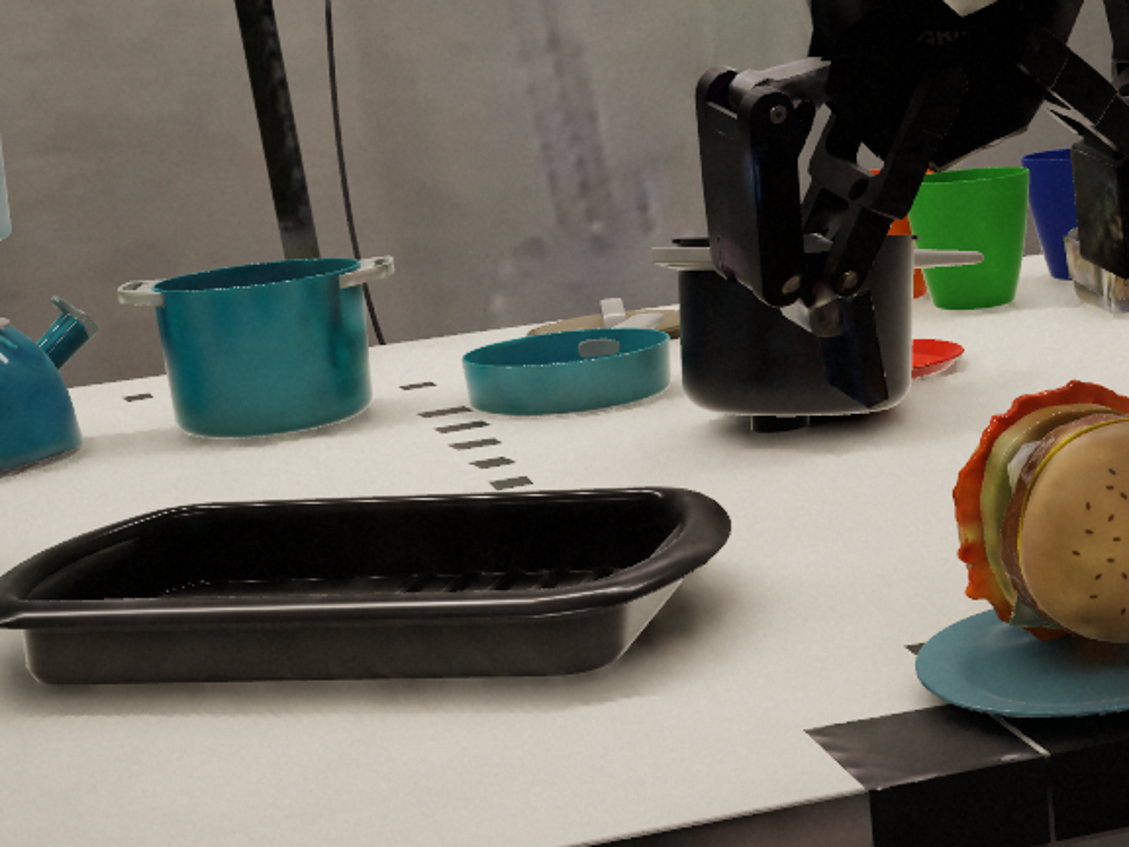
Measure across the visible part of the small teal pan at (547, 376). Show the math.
Real size ≈ 10.9 cm
Edge pixels: (466, 392), (670, 352)
Size in the image = √((670 − 466)² + (392 − 352)²) = 208 px
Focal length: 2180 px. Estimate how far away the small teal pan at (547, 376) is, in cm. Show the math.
Distance = focal length × real size / size in the image = 2180 × 10.9 / 208 = 114.2 cm
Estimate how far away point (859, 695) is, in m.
0.64
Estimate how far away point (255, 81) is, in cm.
138.1
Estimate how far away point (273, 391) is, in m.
1.13
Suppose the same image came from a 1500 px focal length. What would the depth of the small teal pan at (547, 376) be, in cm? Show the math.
Distance = focal length × real size / size in the image = 1500 × 10.9 / 208 = 78.6 cm
